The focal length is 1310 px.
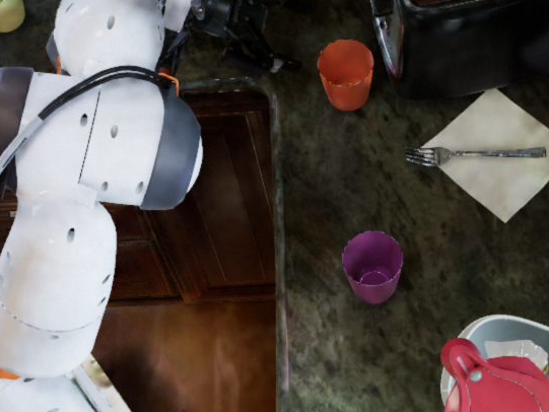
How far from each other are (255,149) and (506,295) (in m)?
0.54

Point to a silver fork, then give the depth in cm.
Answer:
(440, 153), 178.8 cm

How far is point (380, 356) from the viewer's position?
65.80 inches

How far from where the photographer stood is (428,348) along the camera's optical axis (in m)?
1.67

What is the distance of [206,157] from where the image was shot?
2078 mm

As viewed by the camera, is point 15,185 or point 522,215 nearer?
point 15,185

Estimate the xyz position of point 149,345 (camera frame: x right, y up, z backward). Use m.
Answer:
(-0.257, -0.287, -2.702)

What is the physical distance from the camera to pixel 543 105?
5.953 feet

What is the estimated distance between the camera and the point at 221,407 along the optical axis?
8.616 ft

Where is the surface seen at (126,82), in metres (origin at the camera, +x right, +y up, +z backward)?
(-0.140, 0.116, -1.239)

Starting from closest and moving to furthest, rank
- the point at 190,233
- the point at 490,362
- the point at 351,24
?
1. the point at 490,362
2. the point at 351,24
3. the point at 190,233

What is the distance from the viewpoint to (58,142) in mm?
1191

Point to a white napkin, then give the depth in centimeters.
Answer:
[524, 174], 176.6 centimeters

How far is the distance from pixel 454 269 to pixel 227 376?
1029 millimetres

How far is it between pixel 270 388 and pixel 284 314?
37.40 inches

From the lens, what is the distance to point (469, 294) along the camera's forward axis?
1.70 metres

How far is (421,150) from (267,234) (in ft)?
2.01

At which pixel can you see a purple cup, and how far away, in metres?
[378, 270], 1.725 metres

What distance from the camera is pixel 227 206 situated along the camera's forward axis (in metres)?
2.23

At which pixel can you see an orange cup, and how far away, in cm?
[339,77], 185.9 cm

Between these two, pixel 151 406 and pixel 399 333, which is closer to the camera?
pixel 399 333
